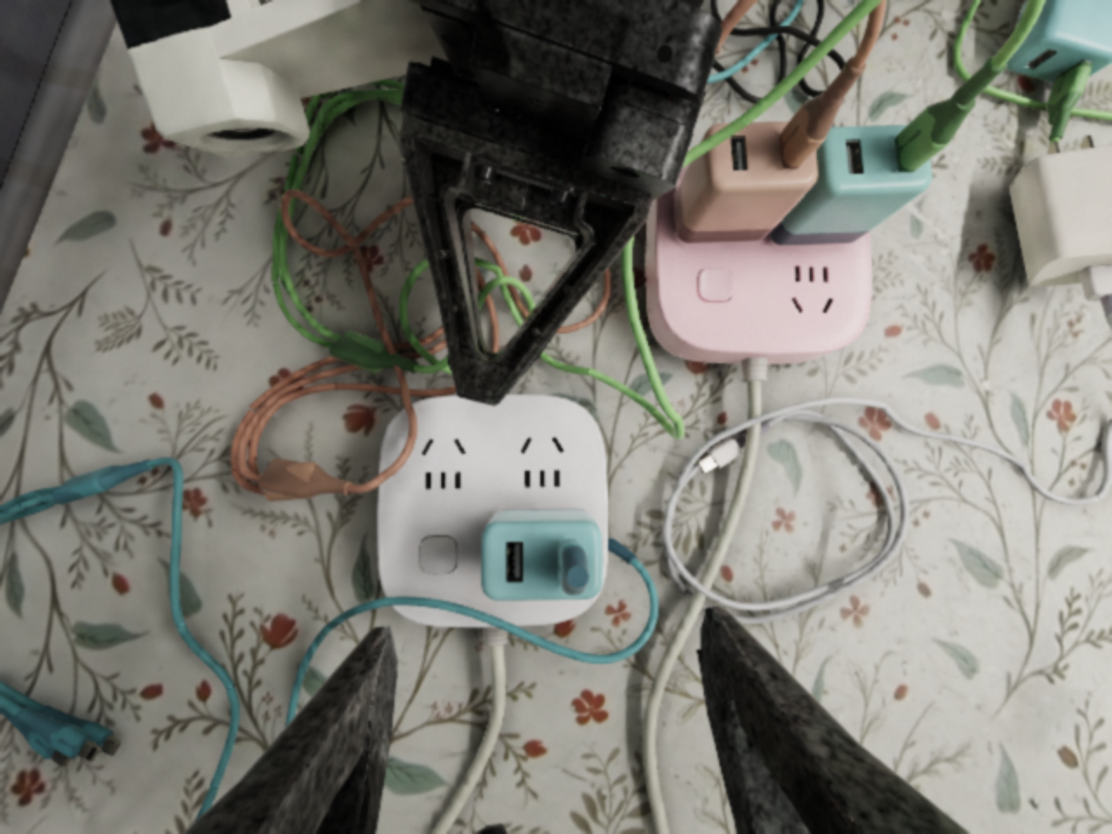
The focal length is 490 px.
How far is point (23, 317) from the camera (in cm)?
24.2
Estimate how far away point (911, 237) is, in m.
0.257
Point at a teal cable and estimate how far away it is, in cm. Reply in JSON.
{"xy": [52, 496], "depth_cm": 22.4}
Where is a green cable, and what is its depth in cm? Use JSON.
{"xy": [358, 344], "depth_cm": 22.9}
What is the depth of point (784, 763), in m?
0.063
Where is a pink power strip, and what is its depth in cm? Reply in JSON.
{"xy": [772, 289], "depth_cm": 22.0}
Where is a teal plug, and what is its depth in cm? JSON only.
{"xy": [572, 562], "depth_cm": 13.9}
